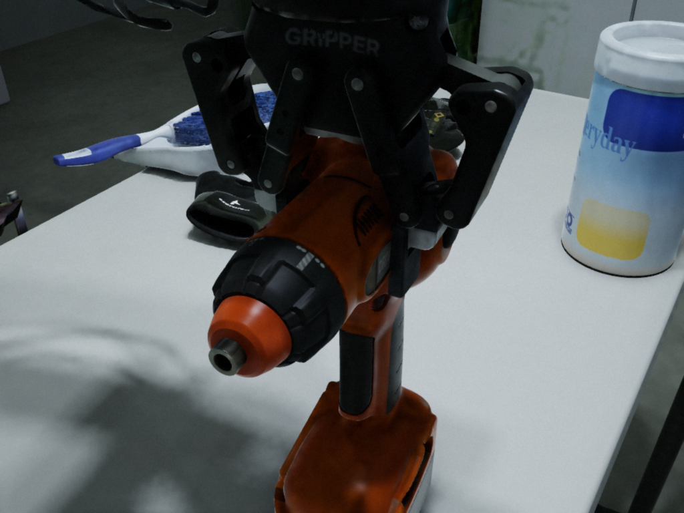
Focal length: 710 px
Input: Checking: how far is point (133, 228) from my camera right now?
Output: 75.6 cm
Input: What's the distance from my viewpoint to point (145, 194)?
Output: 81.7 cm
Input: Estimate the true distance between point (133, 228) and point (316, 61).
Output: 53.3 cm
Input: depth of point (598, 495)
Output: 49.4 cm
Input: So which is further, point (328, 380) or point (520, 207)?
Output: Point (520, 207)
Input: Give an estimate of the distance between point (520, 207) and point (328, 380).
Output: 33.9 cm
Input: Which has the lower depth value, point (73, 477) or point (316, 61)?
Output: Point (316, 61)
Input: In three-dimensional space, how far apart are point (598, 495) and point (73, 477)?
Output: 36.2 cm
